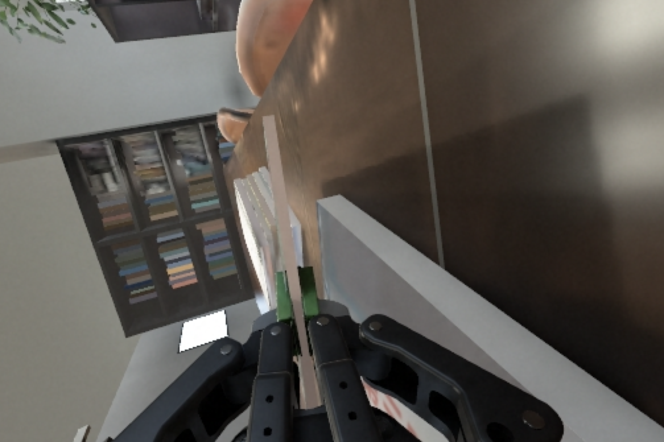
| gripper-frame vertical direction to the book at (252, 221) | down |
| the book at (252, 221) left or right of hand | left |
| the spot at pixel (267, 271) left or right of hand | left |
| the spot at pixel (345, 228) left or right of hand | right |
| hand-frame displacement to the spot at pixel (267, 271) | left by 1.1 inches, down by 8.9 inches and forward by 13.7 inches |
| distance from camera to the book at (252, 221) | 23.0 inches |
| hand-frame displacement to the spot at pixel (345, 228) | right by 2.1 inches, down by 0.9 inches and forward by 4.4 inches |
